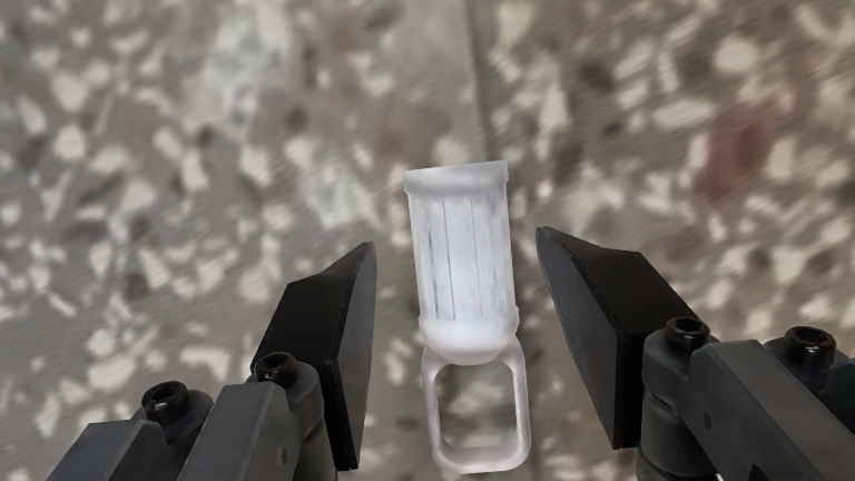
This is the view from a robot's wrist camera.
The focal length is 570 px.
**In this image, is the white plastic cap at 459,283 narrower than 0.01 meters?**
No

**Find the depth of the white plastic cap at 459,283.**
The depth is 0.141 meters.

